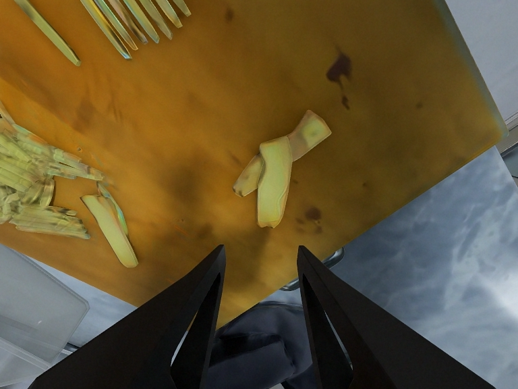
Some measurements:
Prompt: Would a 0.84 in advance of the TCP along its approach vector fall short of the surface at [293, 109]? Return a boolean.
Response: true

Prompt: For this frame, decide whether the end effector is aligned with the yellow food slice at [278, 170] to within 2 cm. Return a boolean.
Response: false

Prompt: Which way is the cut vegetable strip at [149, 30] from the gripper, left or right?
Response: left

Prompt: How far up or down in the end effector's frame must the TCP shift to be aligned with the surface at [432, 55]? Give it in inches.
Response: up 4.0

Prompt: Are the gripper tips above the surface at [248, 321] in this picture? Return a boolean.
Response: true

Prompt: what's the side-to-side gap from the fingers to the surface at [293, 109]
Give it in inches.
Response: right 0.8

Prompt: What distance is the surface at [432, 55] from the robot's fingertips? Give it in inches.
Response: 5.8

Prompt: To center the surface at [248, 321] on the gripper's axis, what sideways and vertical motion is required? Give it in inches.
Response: left 0.6, down 6.5

